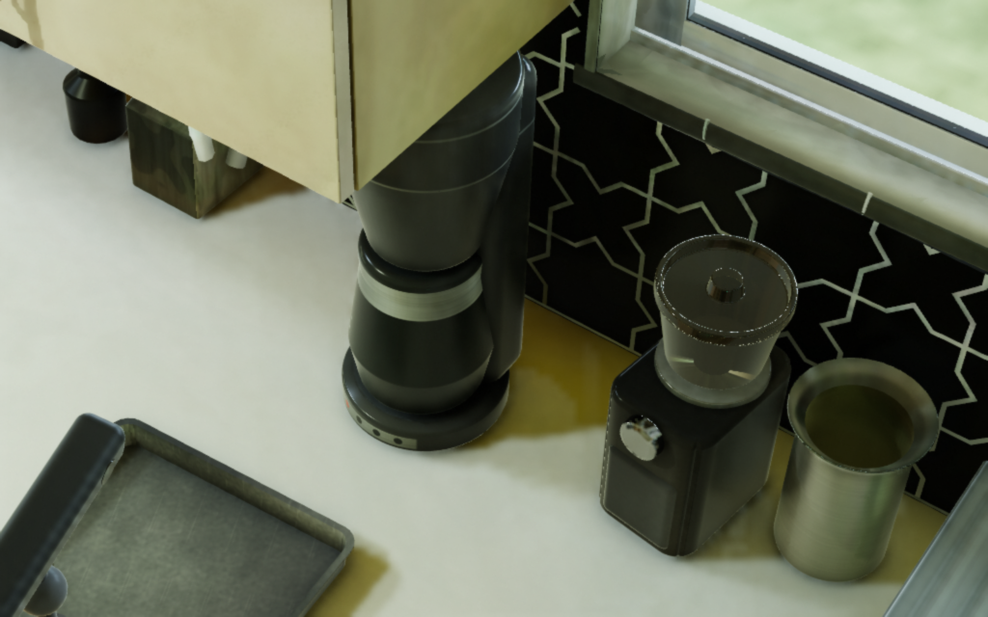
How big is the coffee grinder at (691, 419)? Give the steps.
Actual span ~ 30.3 cm
Edge pixels: (662, 553), (732, 235)
Span in pixels = sqrt((732 - 662)**2 + (553 - 235)**2) = 326 px
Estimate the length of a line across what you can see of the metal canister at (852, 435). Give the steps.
Actual span ~ 20.9 cm
Edge pixels: (795, 567), (885, 363)
Span in pixels = sqrt((885 - 795)**2 + (567 - 363)**2) = 223 px
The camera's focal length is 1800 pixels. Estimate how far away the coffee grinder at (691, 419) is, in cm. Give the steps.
Distance = focal length * actual span / span in pixels = 1800 * 30.3 / 326 = 167.3 cm
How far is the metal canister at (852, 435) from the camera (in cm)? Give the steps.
Distance = focal length * actual span / span in pixels = 1800 * 20.9 / 223 = 168.7 cm
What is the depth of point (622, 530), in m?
1.695
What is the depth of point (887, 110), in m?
1.551
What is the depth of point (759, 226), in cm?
163.2
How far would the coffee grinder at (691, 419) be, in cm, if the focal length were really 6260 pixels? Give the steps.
Distance = focal length * actual span / span in pixels = 6260 * 30.3 / 326 = 581.8 cm
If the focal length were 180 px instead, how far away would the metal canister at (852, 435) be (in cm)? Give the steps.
Distance = focal length * actual span / span in pixels = 180 * 20.9 / 223 = 16.9 cm
